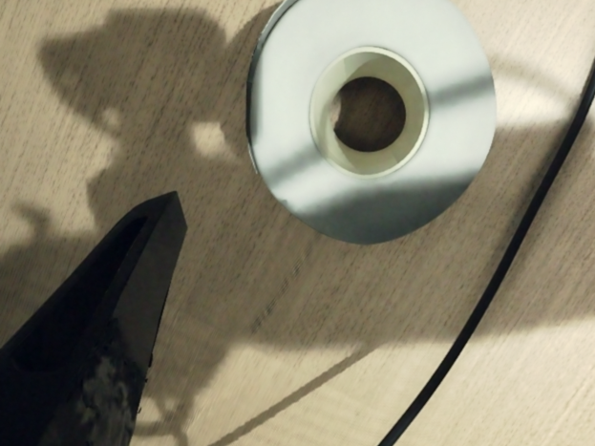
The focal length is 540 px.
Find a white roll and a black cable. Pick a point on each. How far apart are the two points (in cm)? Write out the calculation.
White roll: at (359, 33), depth ≈ 15.8 cm
Black cable: at (535, 201), depth ≈ 25.3 cm
Difference across the image ≈ 9.1 cm
Depth difference = 25.3 - 15.8 = 9.5 cm
Straight-line distance = √(difference across the image² + depth difference²) = √(9.1² + 9.5²) = 13.2 cm
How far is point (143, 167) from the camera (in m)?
0.265
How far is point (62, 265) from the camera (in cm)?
27.7
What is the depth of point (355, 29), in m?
0.158
